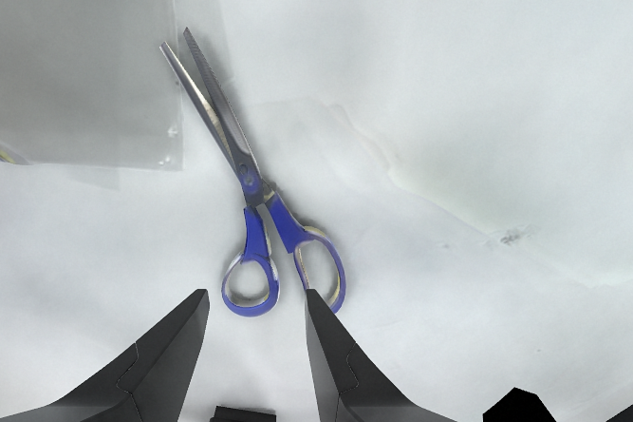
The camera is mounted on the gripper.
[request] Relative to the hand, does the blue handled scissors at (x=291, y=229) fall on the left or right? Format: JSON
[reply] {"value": "right"}
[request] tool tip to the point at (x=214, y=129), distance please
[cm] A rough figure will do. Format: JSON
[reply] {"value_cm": 10}
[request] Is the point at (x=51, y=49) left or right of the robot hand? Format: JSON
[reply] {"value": "left"}
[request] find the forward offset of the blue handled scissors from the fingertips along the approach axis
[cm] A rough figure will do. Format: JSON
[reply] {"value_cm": 7}
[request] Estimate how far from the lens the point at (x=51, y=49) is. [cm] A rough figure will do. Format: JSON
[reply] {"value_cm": 15}
